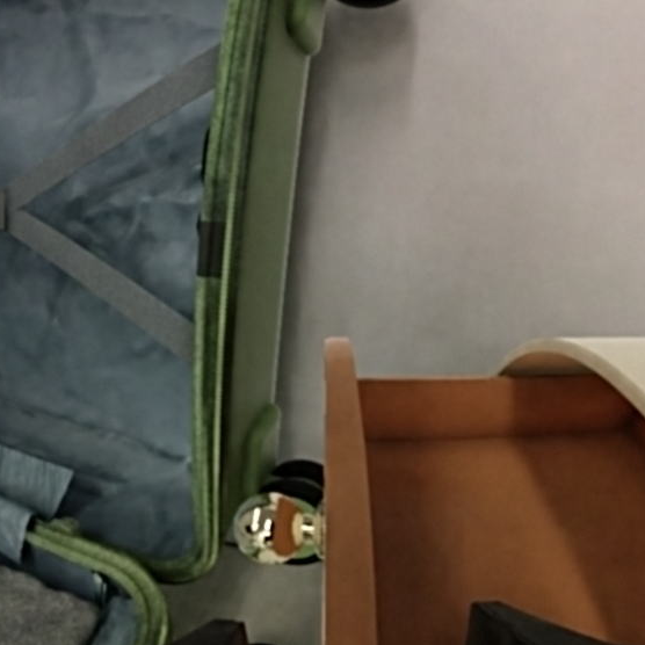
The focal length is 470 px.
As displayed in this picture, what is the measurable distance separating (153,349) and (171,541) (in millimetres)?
128

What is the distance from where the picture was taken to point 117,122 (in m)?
0.208

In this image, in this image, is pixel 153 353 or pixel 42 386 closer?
pixel 153 353

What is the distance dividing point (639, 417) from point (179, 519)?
0.899 feet

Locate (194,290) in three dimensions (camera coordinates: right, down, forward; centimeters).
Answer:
(-8.0, -2.0, 28.7)

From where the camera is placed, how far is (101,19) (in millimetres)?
254

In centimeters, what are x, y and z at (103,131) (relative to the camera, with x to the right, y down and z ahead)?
(-11.4, -10.0, 21.3)

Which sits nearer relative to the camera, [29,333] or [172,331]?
[172,331]

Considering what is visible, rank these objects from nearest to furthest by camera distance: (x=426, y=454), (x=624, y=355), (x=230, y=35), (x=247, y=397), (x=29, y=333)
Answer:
(x=624, y=355), (x=230, y=35), (x=426, y=454), (x=247, y=397), (x=29, y=333)

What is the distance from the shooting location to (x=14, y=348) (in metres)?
0.340

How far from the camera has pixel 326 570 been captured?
0.061 m

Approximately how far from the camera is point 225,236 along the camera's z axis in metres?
0.171

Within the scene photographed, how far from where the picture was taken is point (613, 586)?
0.114m

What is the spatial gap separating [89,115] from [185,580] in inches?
11.76

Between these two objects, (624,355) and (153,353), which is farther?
(153,353)

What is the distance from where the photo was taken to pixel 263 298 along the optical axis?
0.780ft

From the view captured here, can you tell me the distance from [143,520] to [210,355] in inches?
6.26

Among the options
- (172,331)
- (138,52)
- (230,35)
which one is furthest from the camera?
(138,52)

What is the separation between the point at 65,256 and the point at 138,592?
184mm

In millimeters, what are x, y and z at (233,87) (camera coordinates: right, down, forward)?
(-33, -89, 160)

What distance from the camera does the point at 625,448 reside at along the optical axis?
183mm

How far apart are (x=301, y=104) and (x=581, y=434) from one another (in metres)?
0.224

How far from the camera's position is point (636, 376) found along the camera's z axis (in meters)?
0.101
